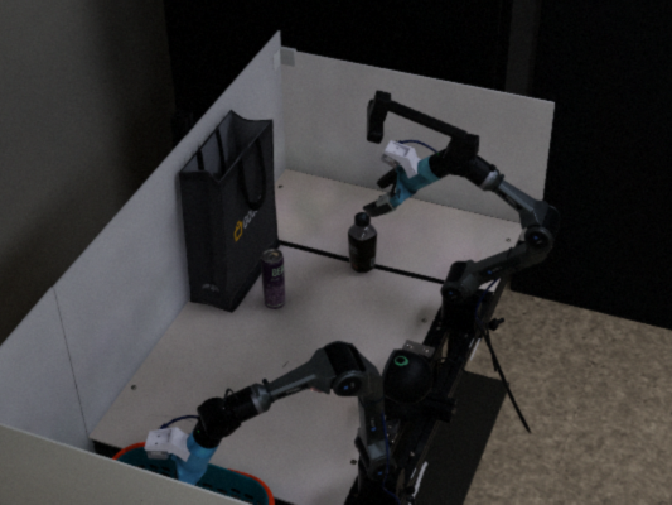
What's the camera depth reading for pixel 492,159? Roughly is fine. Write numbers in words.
Three hundred six centimetres
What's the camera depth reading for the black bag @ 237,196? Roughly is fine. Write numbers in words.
Two hundred seventy-six centimetres
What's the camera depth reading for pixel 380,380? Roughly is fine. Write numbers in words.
Two hundred twenty-three centimetres
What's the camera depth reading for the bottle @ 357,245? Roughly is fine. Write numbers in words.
Two hundred ninety-three centimetres
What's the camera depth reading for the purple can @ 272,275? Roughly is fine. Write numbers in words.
Two hundred eighty-two centimetres
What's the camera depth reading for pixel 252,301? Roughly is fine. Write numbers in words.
Two hundred ninety-two centimetres
